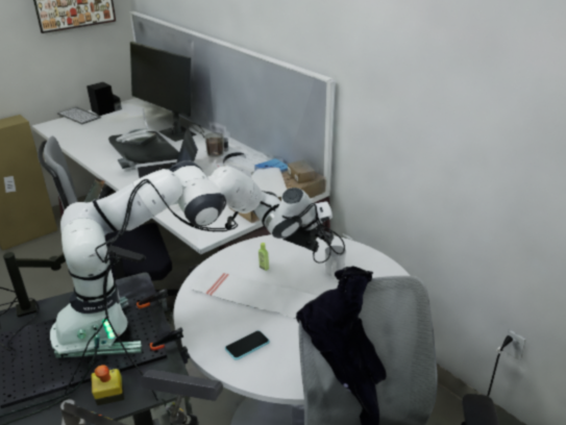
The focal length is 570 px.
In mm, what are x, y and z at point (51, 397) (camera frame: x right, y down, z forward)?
(-637, 509, 1563)

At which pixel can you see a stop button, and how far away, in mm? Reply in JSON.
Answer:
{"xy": [103, 380], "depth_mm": 1531}

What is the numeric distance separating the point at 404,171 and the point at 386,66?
440mm

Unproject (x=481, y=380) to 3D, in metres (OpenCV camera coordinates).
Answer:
(0.869, 0.739, 2.489)

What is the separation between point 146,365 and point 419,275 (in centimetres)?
136.3

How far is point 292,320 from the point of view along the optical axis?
6.547ft

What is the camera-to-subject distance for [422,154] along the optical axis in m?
2.31

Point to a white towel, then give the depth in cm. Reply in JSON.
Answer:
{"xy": [277, 296], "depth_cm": 210.1}

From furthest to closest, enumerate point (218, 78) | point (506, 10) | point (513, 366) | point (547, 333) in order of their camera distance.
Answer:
1. point (218, 78)
2. point (513, 366)
3. point (547, 333)
4. point (506, 10)

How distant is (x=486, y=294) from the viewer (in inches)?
90.53

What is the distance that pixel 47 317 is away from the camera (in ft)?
6.05

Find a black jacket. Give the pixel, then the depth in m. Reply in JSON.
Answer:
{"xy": [360, 376], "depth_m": 1.657}

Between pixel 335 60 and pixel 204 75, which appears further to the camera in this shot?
pixel 204 75

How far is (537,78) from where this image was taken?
1835mm

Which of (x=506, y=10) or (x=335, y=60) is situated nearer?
(x=506, y=10)

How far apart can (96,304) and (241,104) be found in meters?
1.73

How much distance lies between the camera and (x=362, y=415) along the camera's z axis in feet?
5.69

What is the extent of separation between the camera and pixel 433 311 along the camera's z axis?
257.3cm

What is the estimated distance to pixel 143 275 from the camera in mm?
2028

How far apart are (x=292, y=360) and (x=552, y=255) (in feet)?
3.26
